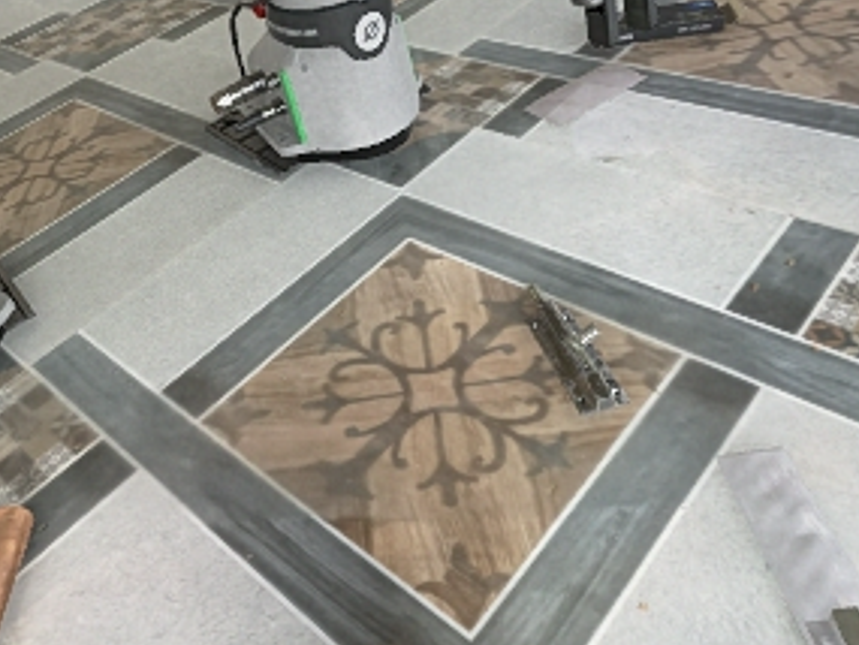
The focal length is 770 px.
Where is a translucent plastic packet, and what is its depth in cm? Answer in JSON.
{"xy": [770, 501], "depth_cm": 42.8}
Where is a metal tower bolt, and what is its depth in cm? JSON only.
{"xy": [565, 336], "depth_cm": 54.8}
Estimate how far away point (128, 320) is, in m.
0.677
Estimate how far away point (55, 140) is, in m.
0.975
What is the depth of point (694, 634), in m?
0.397
